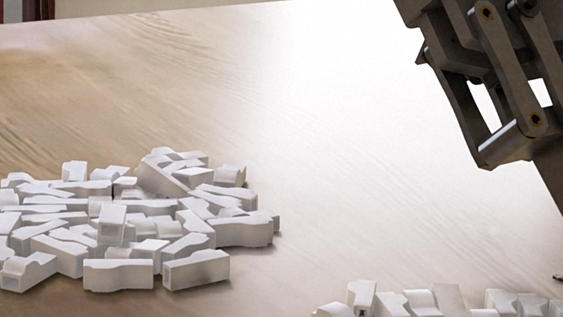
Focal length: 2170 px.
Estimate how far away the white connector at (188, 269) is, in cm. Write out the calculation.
True span ≈ 2.7 cm
Endpoints: (163, 275), (229, 261)
Apparent span = √((229 - 163)² + (275 - 261)²) = 67 px
Distance = focal length · true span / apparent span = 2170 · 2.7 / 67 = 87.4 cm
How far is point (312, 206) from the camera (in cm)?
93.1
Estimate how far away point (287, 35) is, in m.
1.196
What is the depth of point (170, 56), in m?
1.151
